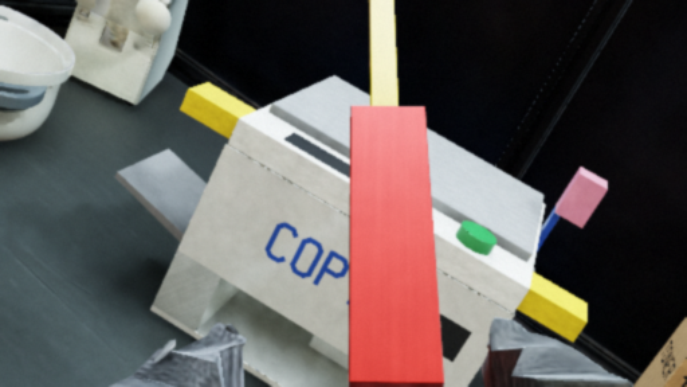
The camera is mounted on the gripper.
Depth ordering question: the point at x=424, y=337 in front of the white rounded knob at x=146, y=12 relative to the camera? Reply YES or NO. YES
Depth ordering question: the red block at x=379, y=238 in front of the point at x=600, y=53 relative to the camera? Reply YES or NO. YES
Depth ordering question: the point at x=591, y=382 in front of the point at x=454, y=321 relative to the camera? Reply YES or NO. YES
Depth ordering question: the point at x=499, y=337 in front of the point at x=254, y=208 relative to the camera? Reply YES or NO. YES
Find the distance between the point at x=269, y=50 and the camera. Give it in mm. The point at x=269, y=50 sits 786 mm from the camera.
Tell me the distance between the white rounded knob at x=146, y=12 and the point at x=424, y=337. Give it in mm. The direct distance between the white rounded knob at x=146, y=12 and the point at x=424, y=337 works out to 550 mm.
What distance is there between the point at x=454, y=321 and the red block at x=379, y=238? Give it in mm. The vector from the point at x=454, y=321 to the red block at x=379, y=238 has a length of 282 mm.
